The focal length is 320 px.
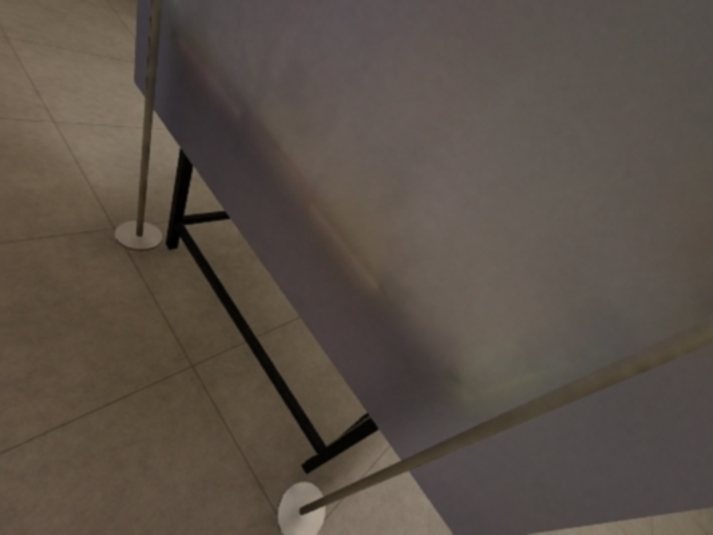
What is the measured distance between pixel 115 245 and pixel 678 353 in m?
1.48

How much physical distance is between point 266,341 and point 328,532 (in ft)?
2.03

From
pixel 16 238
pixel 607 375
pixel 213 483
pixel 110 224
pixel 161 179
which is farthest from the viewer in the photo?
pixel 161 179

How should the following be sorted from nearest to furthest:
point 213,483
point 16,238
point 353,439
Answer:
point 353,439 < point 213,483 < point 16,238

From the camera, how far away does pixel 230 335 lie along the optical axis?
1.18 meters

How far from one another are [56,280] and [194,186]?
0.67 meters

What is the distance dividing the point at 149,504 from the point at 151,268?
723 mm

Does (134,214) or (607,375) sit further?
(134,214)

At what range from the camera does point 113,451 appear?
0.86m

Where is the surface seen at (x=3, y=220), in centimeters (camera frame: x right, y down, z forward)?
(-108.6, -14.5, 109.5)

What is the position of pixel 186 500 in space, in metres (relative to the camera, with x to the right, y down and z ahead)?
(-0.427, 0.592, 0.857)

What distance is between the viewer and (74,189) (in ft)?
4.17

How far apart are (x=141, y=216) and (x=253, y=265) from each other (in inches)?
16.59

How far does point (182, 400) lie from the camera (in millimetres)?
993

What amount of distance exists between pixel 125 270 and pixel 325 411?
835 mm

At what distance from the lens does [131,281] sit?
114.9 cm

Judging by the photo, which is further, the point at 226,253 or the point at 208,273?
the point at 226,253

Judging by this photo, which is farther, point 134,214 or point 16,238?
point 134,214

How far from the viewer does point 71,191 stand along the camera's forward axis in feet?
4.13

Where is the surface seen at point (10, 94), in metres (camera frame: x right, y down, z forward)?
(-1.372, -0.688, 1.410)

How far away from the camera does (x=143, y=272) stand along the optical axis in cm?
118.8

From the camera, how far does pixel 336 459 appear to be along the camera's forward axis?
1074 millimetres

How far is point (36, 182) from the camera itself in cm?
122.2
